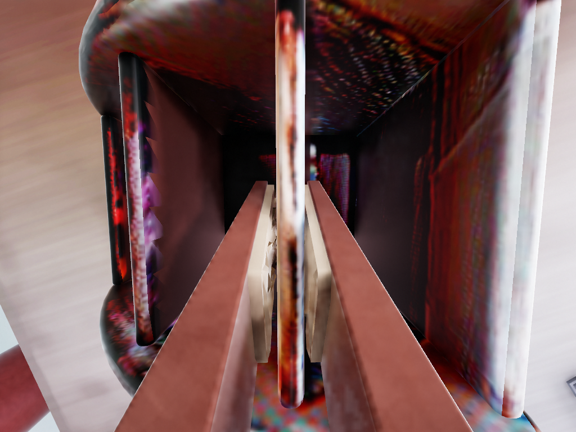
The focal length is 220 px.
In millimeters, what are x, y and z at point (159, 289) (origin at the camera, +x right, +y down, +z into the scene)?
(-43, 25, 73)

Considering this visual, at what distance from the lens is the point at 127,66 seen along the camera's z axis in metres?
0.062

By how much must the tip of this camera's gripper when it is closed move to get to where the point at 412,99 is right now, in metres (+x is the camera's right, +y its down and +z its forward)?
(0.046, -0.043, 0.010)

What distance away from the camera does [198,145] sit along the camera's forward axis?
106 mm

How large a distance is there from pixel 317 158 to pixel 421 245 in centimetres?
9.0

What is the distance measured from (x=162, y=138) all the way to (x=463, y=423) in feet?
0.300

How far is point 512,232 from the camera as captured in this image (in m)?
0.044

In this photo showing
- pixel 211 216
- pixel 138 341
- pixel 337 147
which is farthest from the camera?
pixel 337 147

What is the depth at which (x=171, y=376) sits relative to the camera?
0.019 m

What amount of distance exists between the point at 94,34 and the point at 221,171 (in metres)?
0.089

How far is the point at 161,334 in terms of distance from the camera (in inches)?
2.96

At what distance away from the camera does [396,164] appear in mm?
93

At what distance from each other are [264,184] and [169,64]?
0.160 feet

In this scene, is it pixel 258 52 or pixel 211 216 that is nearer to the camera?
pixel 258 52

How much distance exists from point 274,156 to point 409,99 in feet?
0.276

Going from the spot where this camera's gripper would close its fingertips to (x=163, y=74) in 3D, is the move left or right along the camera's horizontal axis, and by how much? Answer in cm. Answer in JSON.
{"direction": "left", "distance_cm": 4.1}

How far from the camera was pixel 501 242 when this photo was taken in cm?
4.6

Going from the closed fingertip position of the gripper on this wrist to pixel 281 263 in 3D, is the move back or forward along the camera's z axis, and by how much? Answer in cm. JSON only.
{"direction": "back", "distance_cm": 2.5}

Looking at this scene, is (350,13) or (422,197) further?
(422,197)

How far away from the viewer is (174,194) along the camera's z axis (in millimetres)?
83

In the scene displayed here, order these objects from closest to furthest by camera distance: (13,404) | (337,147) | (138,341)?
(138,341) → (337,147) → (13,404)

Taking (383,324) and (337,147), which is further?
(337,147)

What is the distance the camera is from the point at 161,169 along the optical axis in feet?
0.245

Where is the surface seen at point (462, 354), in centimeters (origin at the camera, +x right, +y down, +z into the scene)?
(4.5, 3.6, 5.7)

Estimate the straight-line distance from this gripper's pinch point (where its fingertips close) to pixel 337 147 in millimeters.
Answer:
95

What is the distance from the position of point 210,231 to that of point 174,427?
112 millimetres

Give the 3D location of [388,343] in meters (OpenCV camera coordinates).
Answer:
(0.010, 0.012, 0.021)
